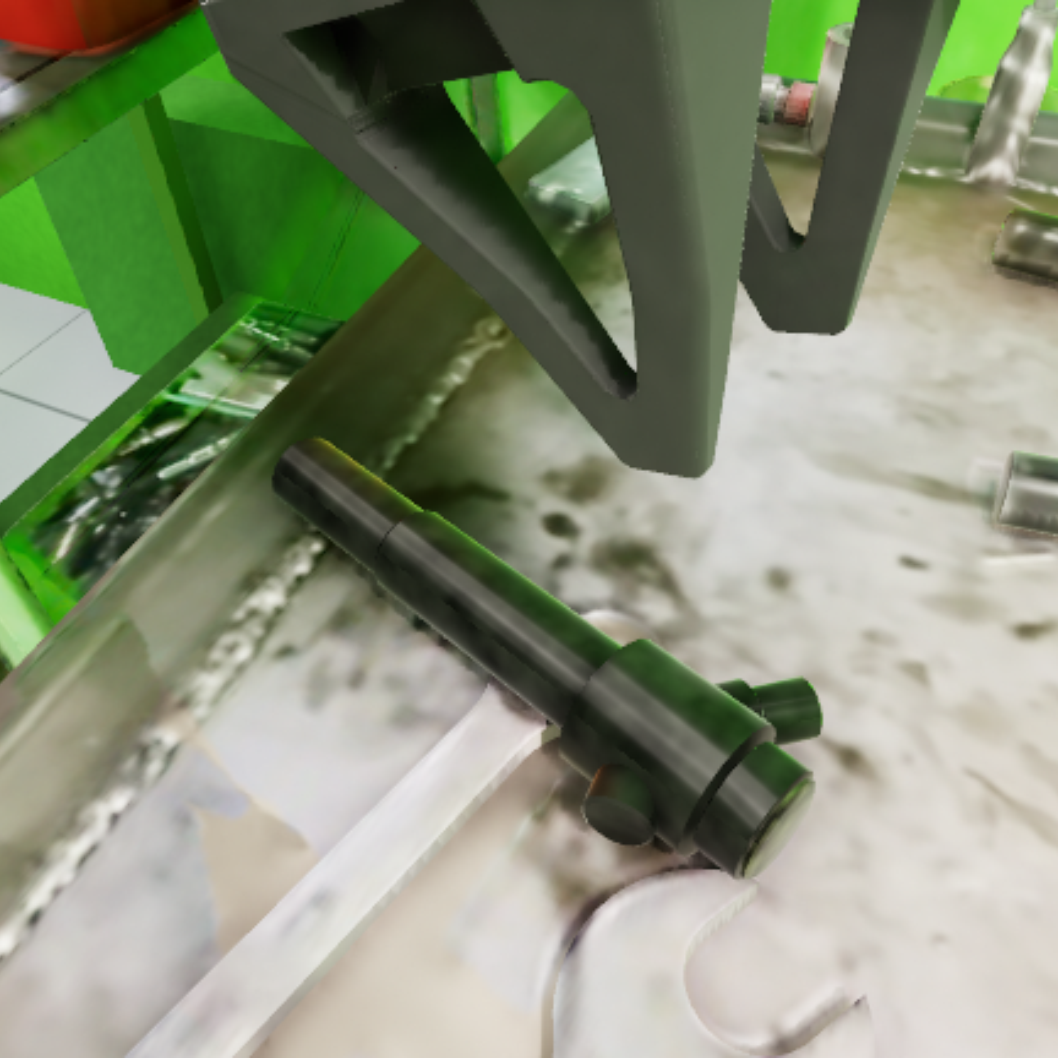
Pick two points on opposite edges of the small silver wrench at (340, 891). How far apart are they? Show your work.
Real span: about 1.7 cm
Endpoints: (315, 867), (373, 923)
Apparent span = sqrt((373 - 315)^2 + (923 - 867)^2) = 81 px
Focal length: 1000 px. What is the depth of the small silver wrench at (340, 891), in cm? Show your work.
Depth = focal length * real span / apparent span = 1000 * 1.7 / 81 = 21.0 cm
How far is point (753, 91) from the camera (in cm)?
9.9
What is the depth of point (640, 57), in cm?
8.6
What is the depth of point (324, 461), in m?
0.269
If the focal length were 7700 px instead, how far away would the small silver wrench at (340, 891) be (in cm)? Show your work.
Depth = focal length * real span / apparent span = 7700 * 1.7 / 81 = 161.6 cm
